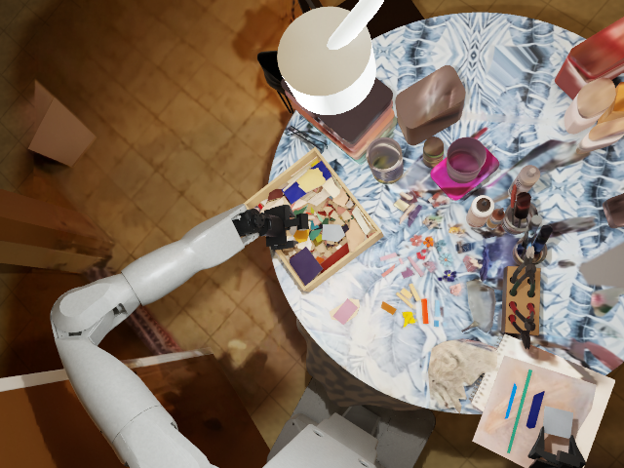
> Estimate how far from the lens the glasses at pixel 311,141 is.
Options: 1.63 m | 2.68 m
1.63 m
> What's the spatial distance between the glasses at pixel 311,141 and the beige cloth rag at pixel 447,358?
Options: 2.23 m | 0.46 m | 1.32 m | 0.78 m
0.78 m
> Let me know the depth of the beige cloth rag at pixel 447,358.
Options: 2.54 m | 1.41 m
1.41 m
